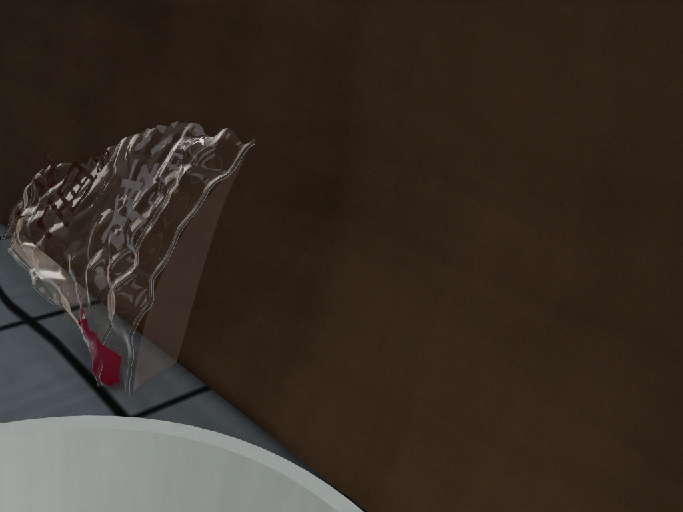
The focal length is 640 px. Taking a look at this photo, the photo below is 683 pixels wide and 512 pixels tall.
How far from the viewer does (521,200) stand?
10.1 cm

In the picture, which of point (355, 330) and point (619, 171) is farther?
point (355, 330)

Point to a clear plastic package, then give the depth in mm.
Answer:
(139,183), 152 mm

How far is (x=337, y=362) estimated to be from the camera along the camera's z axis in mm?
129

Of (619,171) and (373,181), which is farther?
(373,181)

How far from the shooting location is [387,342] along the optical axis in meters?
0.121

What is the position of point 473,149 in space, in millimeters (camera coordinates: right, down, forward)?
(22, -18, 105)

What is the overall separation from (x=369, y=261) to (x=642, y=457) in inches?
2.19

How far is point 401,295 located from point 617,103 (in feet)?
0.160

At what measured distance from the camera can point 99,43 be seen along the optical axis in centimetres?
16.7

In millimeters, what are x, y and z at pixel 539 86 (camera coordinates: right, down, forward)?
(30, -26, 97)

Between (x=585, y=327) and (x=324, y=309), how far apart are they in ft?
0.170

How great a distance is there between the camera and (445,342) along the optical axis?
0.370ft

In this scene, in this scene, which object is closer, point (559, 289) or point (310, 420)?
point (559, 289)

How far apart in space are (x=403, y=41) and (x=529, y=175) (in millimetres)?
33

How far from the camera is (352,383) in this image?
0.417ft

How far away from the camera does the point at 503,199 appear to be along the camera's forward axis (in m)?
0.103

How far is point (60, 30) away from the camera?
17.7 centimetres
